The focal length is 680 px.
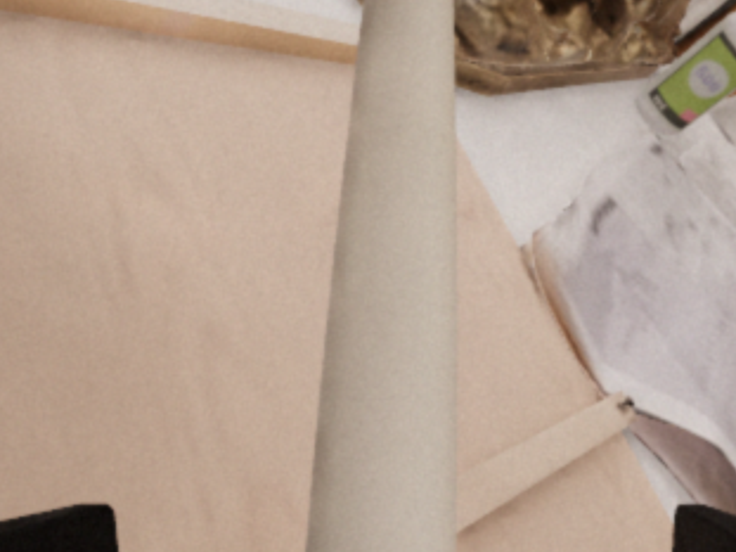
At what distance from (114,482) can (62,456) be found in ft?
0.058

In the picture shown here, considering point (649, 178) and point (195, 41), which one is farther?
point (649, 178)

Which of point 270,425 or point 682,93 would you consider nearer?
point 270,425

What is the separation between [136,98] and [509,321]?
0.736ft

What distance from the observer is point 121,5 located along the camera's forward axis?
0.334 metres

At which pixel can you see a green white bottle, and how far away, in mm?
(704,86), 652 mm

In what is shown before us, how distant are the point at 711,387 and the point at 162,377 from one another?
1.133 feet

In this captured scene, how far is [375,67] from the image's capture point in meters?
0.095

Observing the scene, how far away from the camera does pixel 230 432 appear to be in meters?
0.268

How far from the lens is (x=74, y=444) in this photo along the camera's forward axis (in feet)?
0.785

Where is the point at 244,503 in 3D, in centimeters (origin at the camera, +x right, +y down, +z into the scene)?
(-4.0, 8.1, 25.6)

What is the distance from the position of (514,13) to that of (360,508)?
18.72 inches

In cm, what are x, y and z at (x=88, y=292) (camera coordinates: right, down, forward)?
(-9.7, 0.5, 26.8)

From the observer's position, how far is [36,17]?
0.322 m

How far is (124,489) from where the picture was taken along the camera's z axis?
23.9 cm

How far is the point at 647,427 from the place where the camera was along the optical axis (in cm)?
41.2

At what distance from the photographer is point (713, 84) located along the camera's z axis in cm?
64.6
